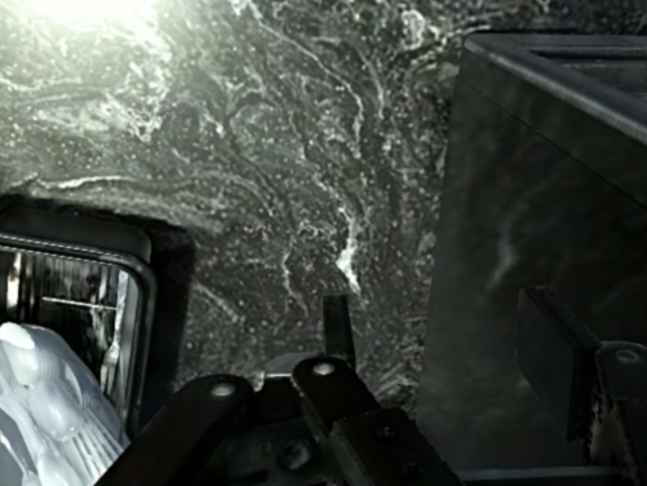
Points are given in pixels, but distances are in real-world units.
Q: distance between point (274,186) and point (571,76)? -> 9.9 inches
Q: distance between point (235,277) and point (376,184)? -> 5.3 inches
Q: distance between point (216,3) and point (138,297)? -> 8.1 inches
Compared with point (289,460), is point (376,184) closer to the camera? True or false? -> false
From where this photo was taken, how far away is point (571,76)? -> 12.3 inches
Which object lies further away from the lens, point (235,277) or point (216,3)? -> point (235,277)
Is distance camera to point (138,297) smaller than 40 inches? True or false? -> true
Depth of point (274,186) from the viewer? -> 20.0 inches
